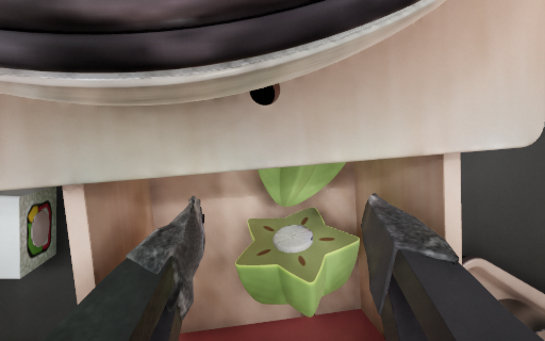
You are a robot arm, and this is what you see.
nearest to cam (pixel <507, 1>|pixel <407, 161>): pixel <507, 1>
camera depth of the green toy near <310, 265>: 150 millimeters
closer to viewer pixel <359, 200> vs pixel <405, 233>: pixel <405, 233>
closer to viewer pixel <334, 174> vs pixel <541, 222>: pixel <334, 174>
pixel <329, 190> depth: 193 millimeters
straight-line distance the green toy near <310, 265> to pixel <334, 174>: 43 millimeters
